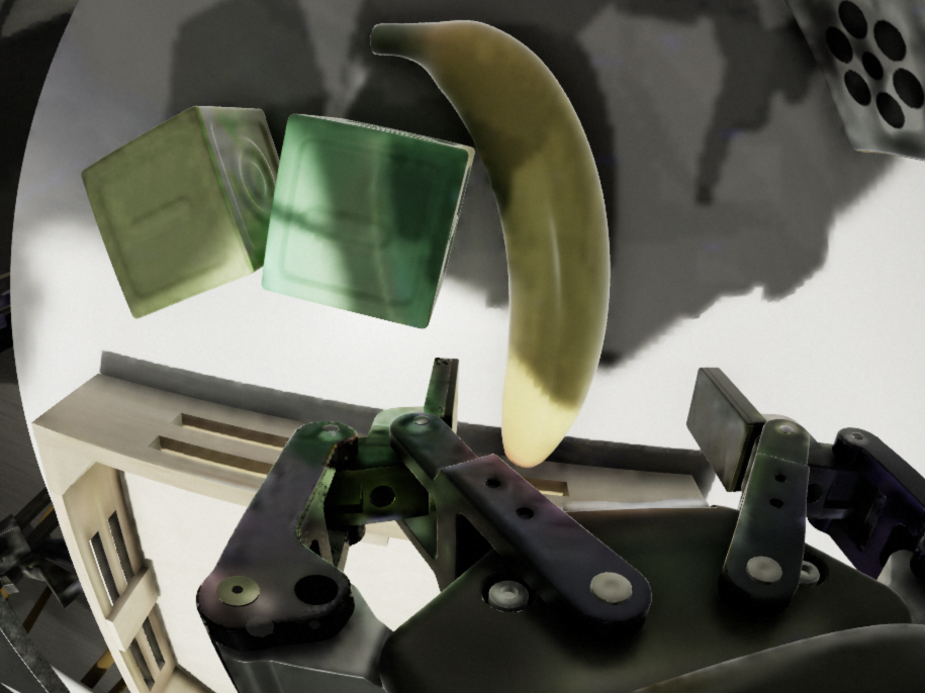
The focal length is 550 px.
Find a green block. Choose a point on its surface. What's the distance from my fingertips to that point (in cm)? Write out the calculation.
Where the fingertips would meet: pixel (576, 382), depth ≈ 16.7 cm
Green block: pixel (356, 242), depth ≈ 15.3 cm
Forward = object depth - fingertip depth = 15.3 - 16.7 = -1.4 cm
Right of the fingertips ≈ -6.5 cm
Down from the fingertips ≈ -4.2 cm
Total distance = √(forward² + right² + down²) = √((-1.4)² + (-6.5)² + (-4.2)²) = 7.9 cm
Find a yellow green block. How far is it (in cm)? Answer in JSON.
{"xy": [200, 200], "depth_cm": 15.0}
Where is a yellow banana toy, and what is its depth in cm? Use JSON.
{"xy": [542, 127], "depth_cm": 15.9}
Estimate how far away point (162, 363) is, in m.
0.23
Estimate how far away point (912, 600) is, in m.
0.07
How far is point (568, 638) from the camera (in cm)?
6.3
